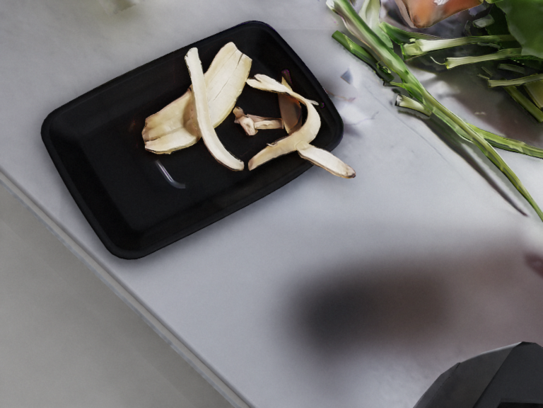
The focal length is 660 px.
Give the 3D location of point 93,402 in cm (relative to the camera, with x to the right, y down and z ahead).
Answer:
(-33.3, 37.1, 123.6)

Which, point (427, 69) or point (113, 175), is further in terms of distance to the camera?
point (427, 69)

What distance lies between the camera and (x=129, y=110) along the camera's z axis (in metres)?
0.534

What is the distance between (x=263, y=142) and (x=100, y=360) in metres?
0.874

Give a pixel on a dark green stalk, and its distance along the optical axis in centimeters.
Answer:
(382, 71), 56.9 centimeters

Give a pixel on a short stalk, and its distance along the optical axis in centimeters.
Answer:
[401,98], 55.9 centimeters

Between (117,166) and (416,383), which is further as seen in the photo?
(117,166)

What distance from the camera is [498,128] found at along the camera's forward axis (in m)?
0.563

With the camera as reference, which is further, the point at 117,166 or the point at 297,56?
the point at 297,56

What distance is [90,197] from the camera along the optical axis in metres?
0.490

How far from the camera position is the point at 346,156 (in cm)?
53.9

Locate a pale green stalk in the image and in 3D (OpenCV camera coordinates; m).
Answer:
(445, 44), at (0.148, -0.136, 0.562)

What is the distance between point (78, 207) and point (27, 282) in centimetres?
91.4

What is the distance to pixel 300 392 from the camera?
0.461 meters

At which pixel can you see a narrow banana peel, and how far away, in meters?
(204, 115), 0.524 meters

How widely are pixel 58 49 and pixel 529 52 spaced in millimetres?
391

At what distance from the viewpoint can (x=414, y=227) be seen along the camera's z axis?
519 mm

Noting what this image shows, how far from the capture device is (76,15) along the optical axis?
571mm

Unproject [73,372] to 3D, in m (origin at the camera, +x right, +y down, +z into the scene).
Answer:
(-0.375, 0.320, 1.254)

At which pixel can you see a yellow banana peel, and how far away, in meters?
[273, 151], 0.520 meters

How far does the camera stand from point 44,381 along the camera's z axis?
124.4 centimetres

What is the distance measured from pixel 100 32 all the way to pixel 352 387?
35.7 cm
